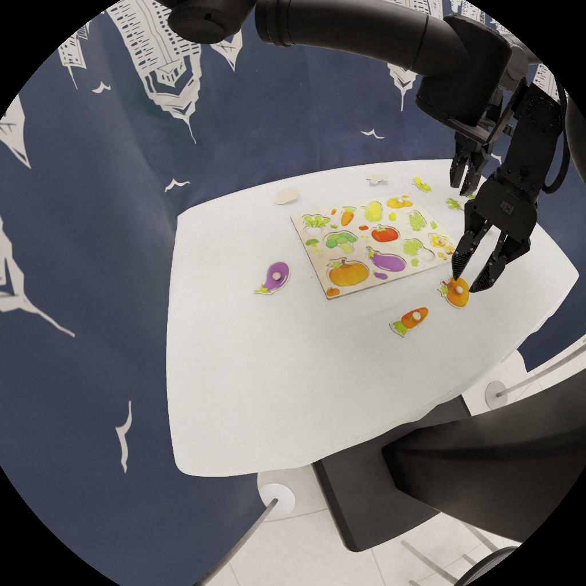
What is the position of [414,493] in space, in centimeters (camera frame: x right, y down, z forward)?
(28.9, 47.9, 35.9)

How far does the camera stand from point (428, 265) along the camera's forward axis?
0.355m

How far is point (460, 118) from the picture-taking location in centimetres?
14.0

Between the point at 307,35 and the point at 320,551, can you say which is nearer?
the point at 307,35

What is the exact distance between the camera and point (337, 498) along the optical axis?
19.60 inches

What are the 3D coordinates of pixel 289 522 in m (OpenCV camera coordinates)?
(-0.013, 0.921, 0.620)

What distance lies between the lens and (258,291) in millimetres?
365

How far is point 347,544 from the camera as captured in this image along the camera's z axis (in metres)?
0.397

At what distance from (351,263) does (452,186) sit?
1.193 feet

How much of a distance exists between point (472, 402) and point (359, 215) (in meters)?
1.040

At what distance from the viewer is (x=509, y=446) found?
0.408 feet

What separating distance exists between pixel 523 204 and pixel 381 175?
44.9 cm

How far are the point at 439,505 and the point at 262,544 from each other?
816 mm

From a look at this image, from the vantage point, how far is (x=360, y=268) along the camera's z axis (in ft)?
1.212

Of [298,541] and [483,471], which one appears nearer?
[483,471]

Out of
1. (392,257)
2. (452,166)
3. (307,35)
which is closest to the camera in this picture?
(307,35)

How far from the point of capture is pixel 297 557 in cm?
50.9

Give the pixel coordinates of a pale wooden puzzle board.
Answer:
(353, 231)
